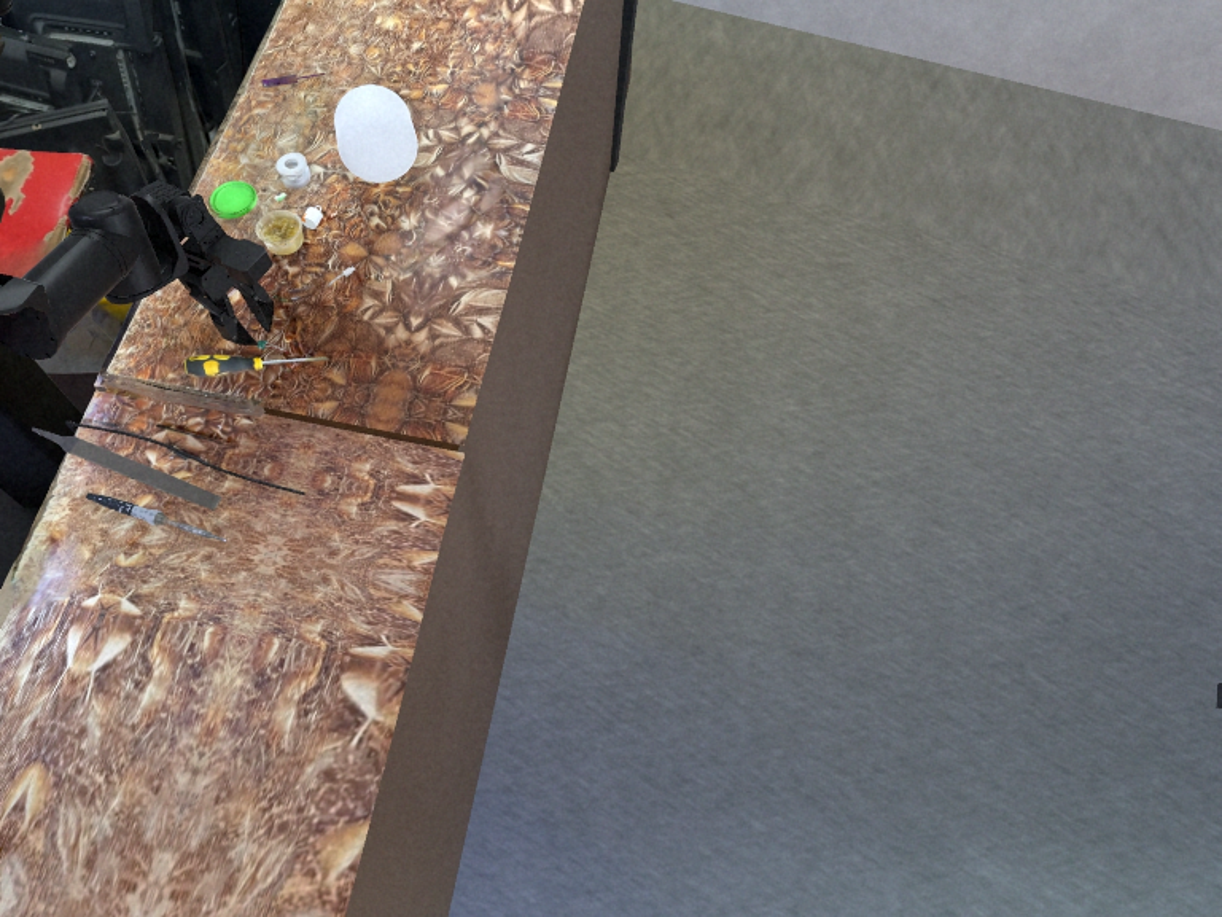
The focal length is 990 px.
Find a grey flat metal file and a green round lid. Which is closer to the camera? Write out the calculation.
Grey flat metal file: at (85, 452), depth ≈ 144.6 cm
Green round lid: at (223, 204), depth ≈ 164.5 cm
Comparison: 144.6 < 164.5
Closer: grey flat metal file
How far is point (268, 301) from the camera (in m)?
1.476
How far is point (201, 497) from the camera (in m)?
1.418
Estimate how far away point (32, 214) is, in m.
2.050
